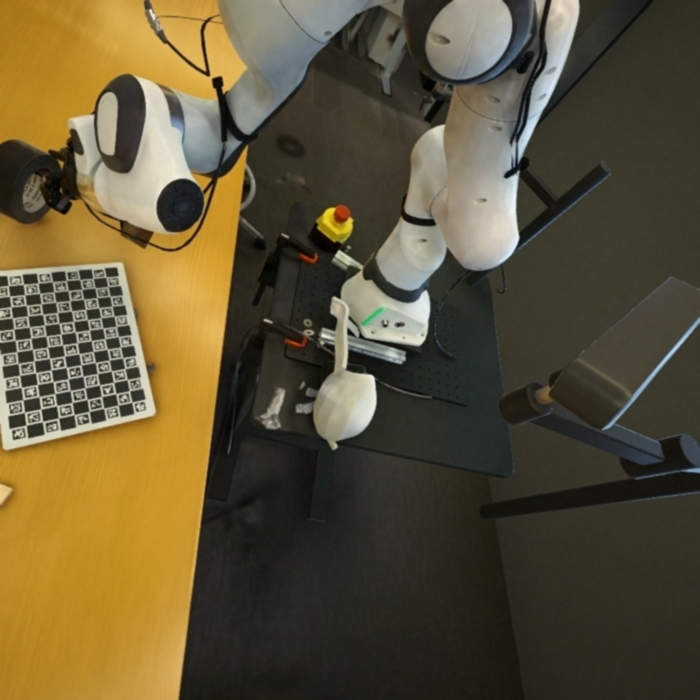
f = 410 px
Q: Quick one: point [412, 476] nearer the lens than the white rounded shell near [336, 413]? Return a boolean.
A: False
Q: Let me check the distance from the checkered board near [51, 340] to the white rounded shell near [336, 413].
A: Looks like 0.48m.
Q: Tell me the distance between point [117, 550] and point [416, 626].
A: Roughly 1.55m in a straight line.
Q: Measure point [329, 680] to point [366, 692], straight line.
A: That's roughly 0.16m.
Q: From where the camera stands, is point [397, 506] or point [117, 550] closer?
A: point [117, 550]
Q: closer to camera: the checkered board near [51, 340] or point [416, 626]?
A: That's the checkered board near [51, 340].
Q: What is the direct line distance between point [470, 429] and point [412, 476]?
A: I'd say 1.15m.
